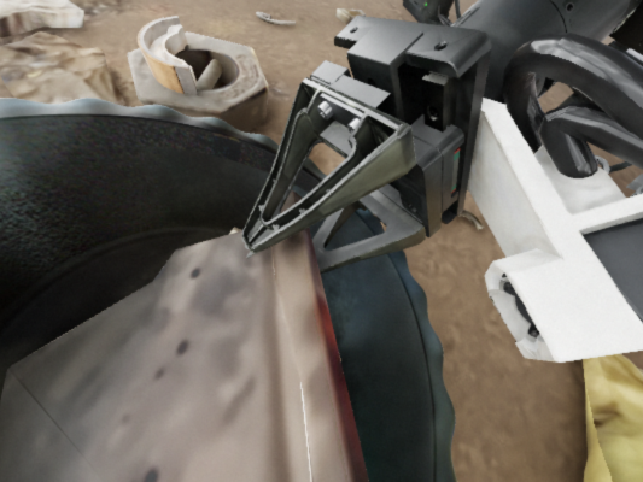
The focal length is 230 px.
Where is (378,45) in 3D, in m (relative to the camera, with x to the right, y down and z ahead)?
(0.020, -0.068, 0.079)

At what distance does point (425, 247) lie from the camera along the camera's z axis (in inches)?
11.03

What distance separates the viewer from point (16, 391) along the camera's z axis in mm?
126

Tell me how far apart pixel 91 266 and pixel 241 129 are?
22.4cm

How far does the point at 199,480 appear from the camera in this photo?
3.17 inches

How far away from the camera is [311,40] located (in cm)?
44.9

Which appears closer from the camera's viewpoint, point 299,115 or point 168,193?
point 299,115

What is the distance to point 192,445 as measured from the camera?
0.285 ft

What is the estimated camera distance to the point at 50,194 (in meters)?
0.143

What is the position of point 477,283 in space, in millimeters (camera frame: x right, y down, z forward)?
(187, 51, 268)

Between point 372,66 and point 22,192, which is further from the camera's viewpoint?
point 22,192

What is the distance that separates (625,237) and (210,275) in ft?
0.522

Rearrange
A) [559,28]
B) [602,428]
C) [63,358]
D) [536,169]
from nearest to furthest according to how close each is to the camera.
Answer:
[536,169], [559,28], [63,358], [602,428]

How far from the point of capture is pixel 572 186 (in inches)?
3.07

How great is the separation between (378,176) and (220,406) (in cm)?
10.7

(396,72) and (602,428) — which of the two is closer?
(396,72)

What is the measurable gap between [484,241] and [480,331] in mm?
120

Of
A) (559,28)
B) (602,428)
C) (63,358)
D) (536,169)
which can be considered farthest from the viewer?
(602,428)

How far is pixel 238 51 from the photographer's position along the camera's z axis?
1.022 ft

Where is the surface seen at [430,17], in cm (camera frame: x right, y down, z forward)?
(25.8, -53.0, 53.1)

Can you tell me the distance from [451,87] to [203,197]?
187 millimetres

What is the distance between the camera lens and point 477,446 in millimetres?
199

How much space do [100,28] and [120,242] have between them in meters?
0.436
